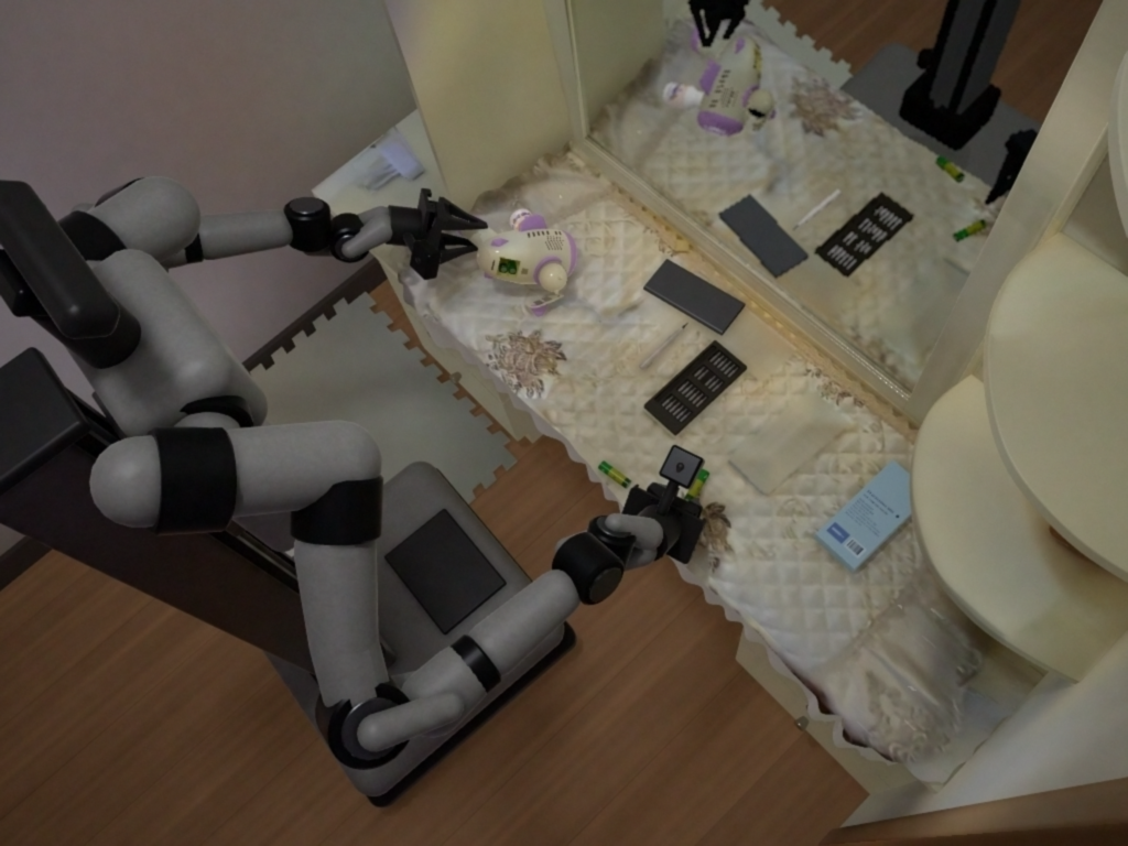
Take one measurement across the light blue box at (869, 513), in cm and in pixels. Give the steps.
Physical size ≈ 6.7 cm
Opposite edges: (853, 497), (891, 535)
Size in pixels = √((891 − 853)² + (535 − 497)²) = 54 px
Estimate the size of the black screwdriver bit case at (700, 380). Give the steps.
Physical size ≈ 14.8 cm
Opposite edges: (658, 421), (731, 353)
Size in pixels = √((731 − 658)² + (421 − 353)²) = 100 px
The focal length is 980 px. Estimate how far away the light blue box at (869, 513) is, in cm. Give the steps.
Depth = focal length × physical size ÷ size in pixels = 980 × 6.7 ÷ 54 = 121.6 cm
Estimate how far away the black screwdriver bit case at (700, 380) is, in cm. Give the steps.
Depth = focal length × physical size ÷ size in pixels = 980 × 14.8 ÷ 100 = 145.0 cm
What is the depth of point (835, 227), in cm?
118.1
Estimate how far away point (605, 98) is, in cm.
141.5
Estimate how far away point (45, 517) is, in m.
0.931
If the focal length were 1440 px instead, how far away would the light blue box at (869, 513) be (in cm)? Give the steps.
Depth = focal length × physical size ÷ size in pixels = 1440 × 6.7 ÷ 54 = 178.7 cm
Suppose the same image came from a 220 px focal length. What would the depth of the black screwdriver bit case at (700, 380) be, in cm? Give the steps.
Depth = focal length × physical size ÷ size in pixels = 220 × 14.8 ÷ 100 = 32.6 cm
